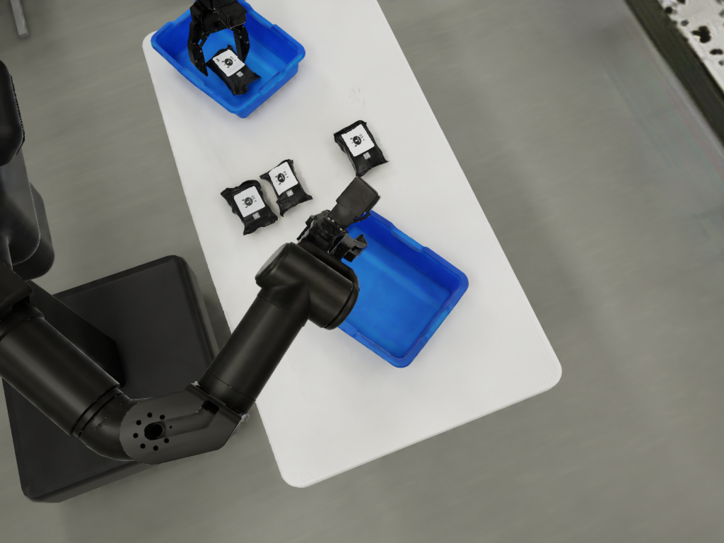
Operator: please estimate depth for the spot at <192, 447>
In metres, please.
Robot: ~0.8 metres
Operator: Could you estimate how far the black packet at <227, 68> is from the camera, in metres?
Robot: ~1.5 metres
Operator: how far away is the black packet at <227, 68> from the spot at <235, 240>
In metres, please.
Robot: ~0.4 metres
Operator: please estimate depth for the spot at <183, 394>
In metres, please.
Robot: ~0.8 metres
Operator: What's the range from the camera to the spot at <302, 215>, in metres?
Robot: ~1.4 metres
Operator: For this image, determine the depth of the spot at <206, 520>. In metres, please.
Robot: ~2.0 metres
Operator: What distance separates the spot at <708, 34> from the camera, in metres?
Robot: ~2.5 metres
